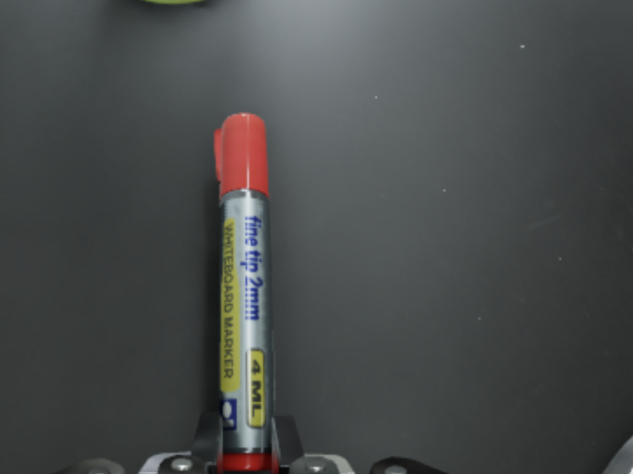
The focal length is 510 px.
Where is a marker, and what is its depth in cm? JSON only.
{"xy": [244, 336], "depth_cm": 15.3}
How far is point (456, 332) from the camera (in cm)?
19.0
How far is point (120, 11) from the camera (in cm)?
26.4
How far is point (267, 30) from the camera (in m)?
0.257
